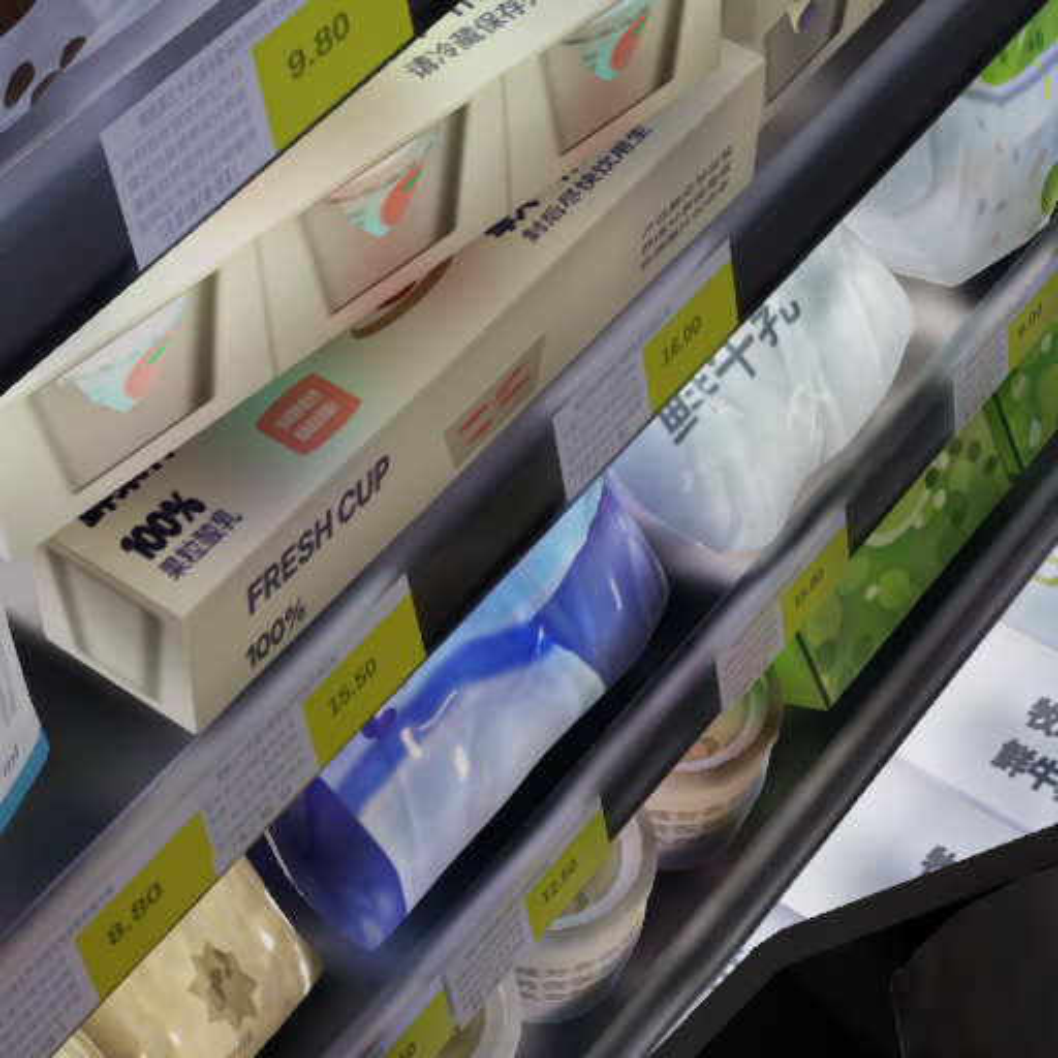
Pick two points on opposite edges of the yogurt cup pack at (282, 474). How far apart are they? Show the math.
Real size ~ 22.2 cm
Edges: (90, 667), (622, 134)
Size in pixels = sqrt((622 - 90)**2 + (667 - 134)**2) = 753 px
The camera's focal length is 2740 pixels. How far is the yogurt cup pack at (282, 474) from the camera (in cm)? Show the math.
Depth = focal length * real size / size in pixels = 2740 * 22.2 / 753 = 80.8 cm
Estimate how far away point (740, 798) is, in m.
1.199
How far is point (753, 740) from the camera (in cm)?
118.7
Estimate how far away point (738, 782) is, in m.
1.186
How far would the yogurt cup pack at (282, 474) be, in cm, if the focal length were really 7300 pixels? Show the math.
Depth = focal length * real size / size in pixels = 7300 * 22.2 / 753 = 215.2 cm
